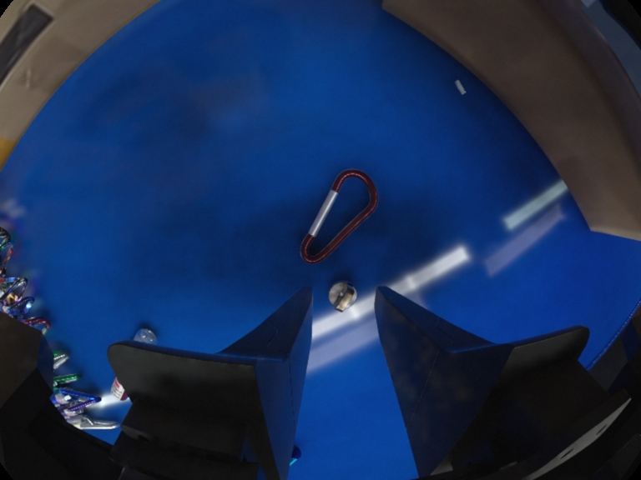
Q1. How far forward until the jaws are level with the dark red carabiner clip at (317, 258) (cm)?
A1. 1.0

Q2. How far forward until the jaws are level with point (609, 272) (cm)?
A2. 1.1

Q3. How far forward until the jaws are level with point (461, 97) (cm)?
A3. 3.0

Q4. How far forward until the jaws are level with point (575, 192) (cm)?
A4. 1.4

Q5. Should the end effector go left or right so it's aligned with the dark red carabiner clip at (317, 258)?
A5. left

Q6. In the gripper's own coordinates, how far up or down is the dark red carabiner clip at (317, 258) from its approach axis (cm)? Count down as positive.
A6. -1.3

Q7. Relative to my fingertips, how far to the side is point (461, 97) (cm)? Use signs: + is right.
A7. +6.2

